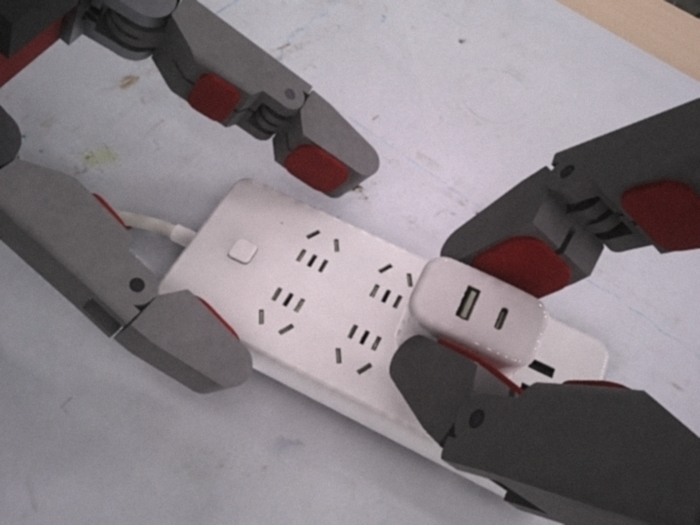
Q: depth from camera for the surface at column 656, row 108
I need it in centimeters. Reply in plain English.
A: That's 43.3 centimetres.
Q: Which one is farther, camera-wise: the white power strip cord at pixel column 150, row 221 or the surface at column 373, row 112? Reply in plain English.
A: The surface at column 373, row 112 is farther.
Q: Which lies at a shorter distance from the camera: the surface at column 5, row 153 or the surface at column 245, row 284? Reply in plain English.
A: The nearer one is the surface at column 5, row 153.
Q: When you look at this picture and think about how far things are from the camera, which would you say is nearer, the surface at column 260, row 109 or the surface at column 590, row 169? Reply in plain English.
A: Looks like the surface at column 590, row 169.
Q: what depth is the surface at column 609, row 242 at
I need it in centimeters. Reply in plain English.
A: Close to 22.1 centimetres.
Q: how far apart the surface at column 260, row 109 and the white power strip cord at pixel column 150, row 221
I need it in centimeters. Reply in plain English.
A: Somewhere around 8.4 centimetres.
